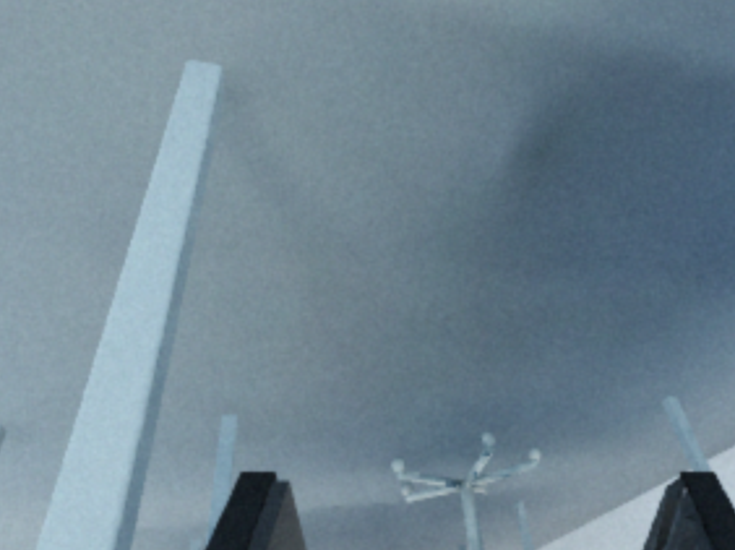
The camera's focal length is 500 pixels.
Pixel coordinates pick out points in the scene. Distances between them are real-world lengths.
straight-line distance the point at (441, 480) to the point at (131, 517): 66.5in
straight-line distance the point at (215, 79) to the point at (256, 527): 23.7in
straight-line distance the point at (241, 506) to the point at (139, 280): 14.6in
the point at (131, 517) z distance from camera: 13.9in
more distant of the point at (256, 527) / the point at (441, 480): the point at (441, 480)
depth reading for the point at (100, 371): 15.1in
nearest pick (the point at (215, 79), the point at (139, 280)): the point at (139, 280)
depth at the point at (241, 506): 3.8in
